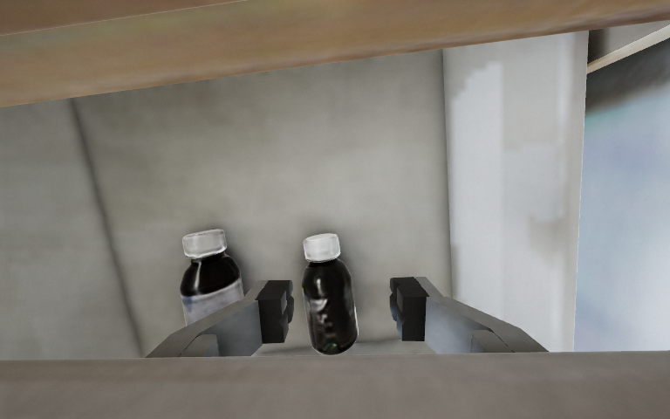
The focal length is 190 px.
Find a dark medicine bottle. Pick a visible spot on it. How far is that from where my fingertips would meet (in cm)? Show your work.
Where the fingertips would meet: at (341, 292), depth ~ 8.9 cm
Dark medicine bottle: at (321, 286), depth ~ 15.7 cm
Ahead = object depth - fingertip depth = 15.7 - 8.9 = 6.8 cm
Right of the fingertips ~ -1.4 cm
Down from the fingertips ~ 2.5 cm
Distance = sqrt(ahead**2 + right**2 + down**2) = sqrt(6.8**2 + (-1.4)**2 + 2.5**2) = 7.4 cm
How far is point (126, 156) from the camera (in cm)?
18.3
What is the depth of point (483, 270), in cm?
14.9
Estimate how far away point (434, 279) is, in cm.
19.6
